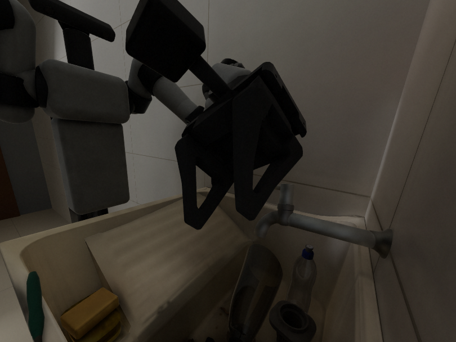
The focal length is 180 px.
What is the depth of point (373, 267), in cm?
26.6
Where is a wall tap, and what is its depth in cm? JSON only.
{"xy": [374, 240], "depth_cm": 22.9}
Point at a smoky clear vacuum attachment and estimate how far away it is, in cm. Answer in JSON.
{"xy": [262, 277], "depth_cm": 48.8}
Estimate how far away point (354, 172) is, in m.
0.459
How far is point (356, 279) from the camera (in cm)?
26.3
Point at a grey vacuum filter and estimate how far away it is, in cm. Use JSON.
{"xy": [282, 316], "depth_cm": 40.5}
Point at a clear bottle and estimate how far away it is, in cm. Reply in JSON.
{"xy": [304, 271], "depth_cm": 43.7}
